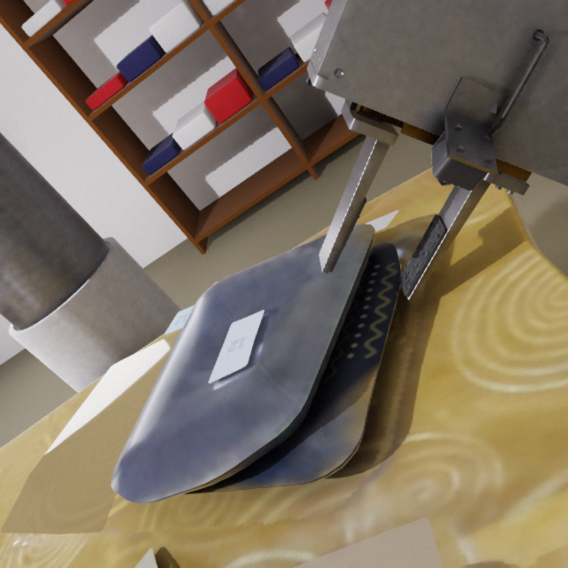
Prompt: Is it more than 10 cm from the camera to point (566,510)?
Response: Yes.

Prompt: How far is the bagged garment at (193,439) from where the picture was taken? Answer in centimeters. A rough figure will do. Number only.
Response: 35

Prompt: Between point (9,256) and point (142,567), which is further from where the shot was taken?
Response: point (9,256)

